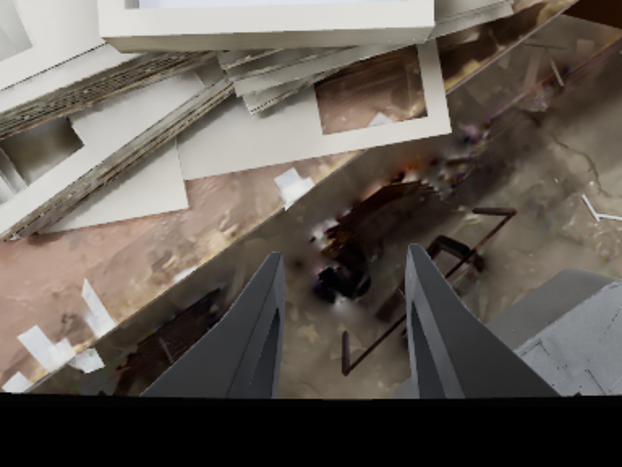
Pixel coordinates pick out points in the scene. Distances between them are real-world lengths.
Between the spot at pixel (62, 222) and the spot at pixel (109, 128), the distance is 5.6 centimetres.
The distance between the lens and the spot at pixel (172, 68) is 22.4 centimetres.
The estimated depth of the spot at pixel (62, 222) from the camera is 25.3 centimetres.
